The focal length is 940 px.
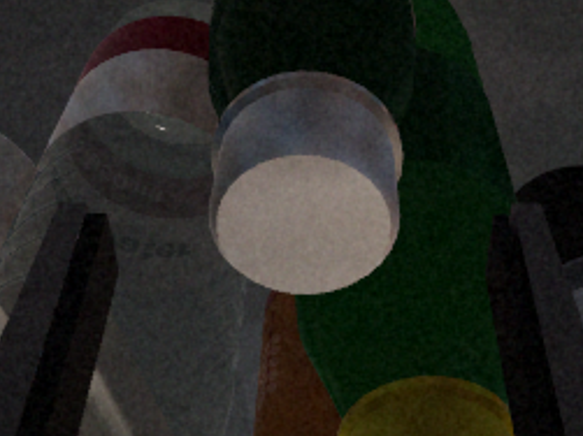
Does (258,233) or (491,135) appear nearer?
(258,233)

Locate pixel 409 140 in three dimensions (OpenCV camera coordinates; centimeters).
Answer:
(2.6, -1.7, 20.7)

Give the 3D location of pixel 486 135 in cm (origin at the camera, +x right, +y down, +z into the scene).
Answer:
(4.7, -2.0, 22.3)

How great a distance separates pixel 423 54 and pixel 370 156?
10.7 cm

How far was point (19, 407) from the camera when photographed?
110mm

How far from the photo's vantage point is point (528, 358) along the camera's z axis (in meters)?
0.114

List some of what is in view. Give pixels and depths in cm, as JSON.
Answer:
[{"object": "small green bottle", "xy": [298, 100], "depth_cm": 14.8}]

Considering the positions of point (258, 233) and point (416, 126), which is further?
point (416, 126)

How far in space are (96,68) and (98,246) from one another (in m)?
0.147

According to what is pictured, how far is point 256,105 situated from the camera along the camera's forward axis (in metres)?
0.152

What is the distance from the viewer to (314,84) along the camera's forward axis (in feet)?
0.498

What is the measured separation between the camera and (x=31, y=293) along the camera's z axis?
12.3 centimetres

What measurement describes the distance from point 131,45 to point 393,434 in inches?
6.03

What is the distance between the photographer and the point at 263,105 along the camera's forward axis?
0.494ft

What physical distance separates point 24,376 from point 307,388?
202mm

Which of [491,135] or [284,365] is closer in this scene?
[491,135]

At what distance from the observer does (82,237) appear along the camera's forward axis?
131mm

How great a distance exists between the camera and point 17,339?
11.8 centimetres
